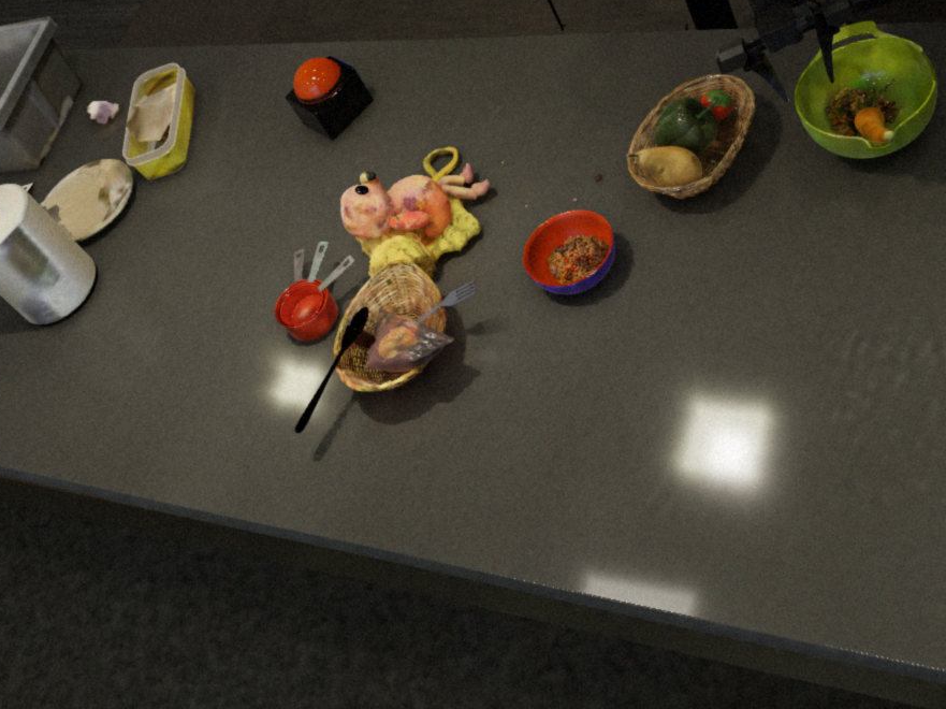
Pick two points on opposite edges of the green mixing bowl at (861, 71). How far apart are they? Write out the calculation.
Real size ≈ 19.3 cm
Edge pixels: (830, 151), (904, 38)
Size in the image = √((904 − 830)² + (151 − 38)²) = 135 px
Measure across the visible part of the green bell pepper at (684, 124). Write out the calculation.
Real size ≈ 8.7 cm
Edge pixels: (656, 123), (717, 126)
Size in the image = √((717 − 656)² + (126 − 123)²) = 61 px
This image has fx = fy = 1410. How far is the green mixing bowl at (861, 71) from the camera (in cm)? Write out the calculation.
Distance from the camera = focal length × real size ÷ size in the image = 1410 × 19.3 ÷ 135 = 201.6 cm
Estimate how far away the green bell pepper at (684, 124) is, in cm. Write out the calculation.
Distance from the camera = focal length × real size ÷ size in the image = 1410 × 8.7 ÷ 61 = 201.1 cm
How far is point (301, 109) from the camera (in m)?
2.457
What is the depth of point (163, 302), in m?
2.408
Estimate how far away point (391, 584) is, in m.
2.987
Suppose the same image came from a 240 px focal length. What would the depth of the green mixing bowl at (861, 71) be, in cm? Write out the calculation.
Distance from the camera = focal length × real size ÷ size in the image = 240 × 19.3 ÷ 135 = 34.3 cm
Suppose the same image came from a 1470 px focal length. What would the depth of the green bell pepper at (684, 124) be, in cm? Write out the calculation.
Distance from the camera = focal length × real size ÷ size in the image = 1470 × 8.7 ÷ 61 = 209.7 cm
